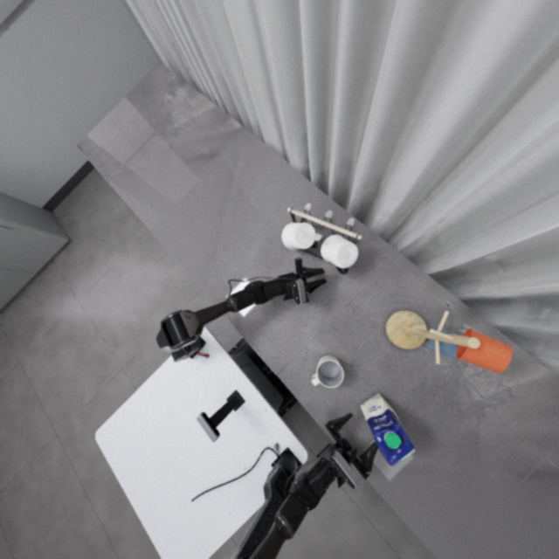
Q1. The point at 125,348 is less than 300 cm from camera, true?
A. No
B. Yes
A1. B.

Q2. The white cup at 332,252 or the point at 541,113: which one is farther away from the camera?
A. the point at 541,113
B. the white cup at 332,252
A2. B.

Q3. What's the camera's distance to the wooden mug tree at 411,333?
A. 41 cm
B. 68 cm
A3. B.

Q4. Work out how far the blue white milk carton at 376,413 is from the camera's viewpoint.
A. 64 cm
B. 122 cm
C. 33 cm
A4. A.

Q5. How far apart, point to point, are the point at 497,260 and the point at 125,348?
A. 506 cm
B. 239 cm
A5. B.

Q6. For the log: distance between the white cup at 332,252 and the wooden mug tree at 411,333?
A. 185 cm
B. 35 cm
C. 106 cm
D. 61 cm
A6. B.

Q7. Camera distance of the black wire cup rack at 351,219?
A. 32 cm
B. 319 cm
C. 148 cm
D. 69 cm
A7. D.

Q8. depth of the cream white mug at 331,376
A. 77 cm
B. 171 cm
C. 256 cm
D. 115 cm
A8. A.

